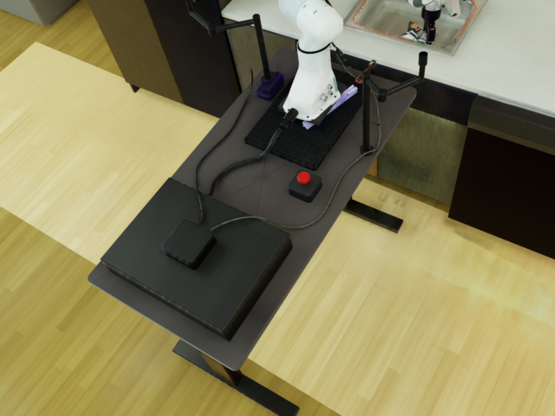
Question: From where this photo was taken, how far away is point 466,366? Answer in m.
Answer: around 2.32 m

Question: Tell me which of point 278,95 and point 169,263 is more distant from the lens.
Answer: point 278,95

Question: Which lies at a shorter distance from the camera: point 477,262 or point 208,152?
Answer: point 208,152

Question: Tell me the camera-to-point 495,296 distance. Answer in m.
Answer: around 2.47 m

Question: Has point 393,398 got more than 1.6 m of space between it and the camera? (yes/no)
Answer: yes

